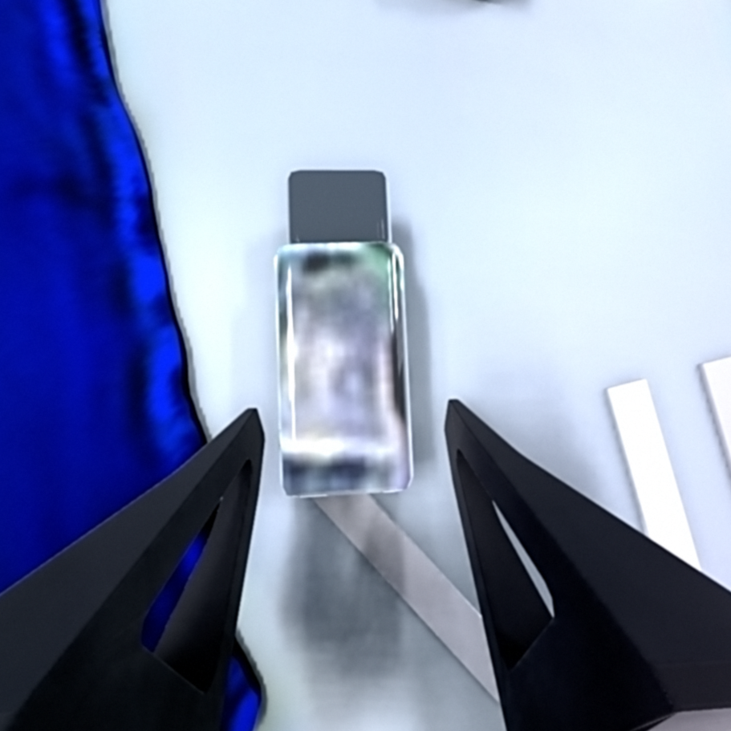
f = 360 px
What is the distance between the spot at [318, 470] and the white strip near [408, 567], measured point to point? Answer in a sentence.
distance from the spot at [318, 470] to the white strip near [408, 567] is roughly 6.3 centimeters

What is the distance between the spot at [637, 481] and the bottle near [365, 348], measured point to point? Answer in a sentence.
distance from the spot at [637, 481] to the bottle near [365, 348] is roughly 12.0 centimeters

What is the distance between the spot at [40, 69] and the spot at [395, 330], measured point to point? Answer in a sentence.
distance from the spot at [40, 69] to the spot at [395, 330] is roughly 14.8 centimeters

What is the distance between the spot at [522, 492] and the spot at [98, 44], measured point to point? Answer in a sentence.
distance from the spot at [522, 492] to the spot at [98, 44] is roughly 20.5 centimeters

What's the distance to the white strip near [408, 567] from the camera position? Answer in a sentence.
The camera is separated from the white strip near [408, 567] by 13.2 centimeters.

Tell me: the bottle near [365, 348] or the spot at [98, 44], which is nearer the camera? Answer in a sentence.
Looking at the bottle near [365, 348] and the spot at [98, 44], the camera sits closer to the bottle near [365, 348].

For this image, determine the depth of the spot at [318, 470]. Answer in a sentence.
The spot at [318, 470] sits 9.7 centimeters from the camera.

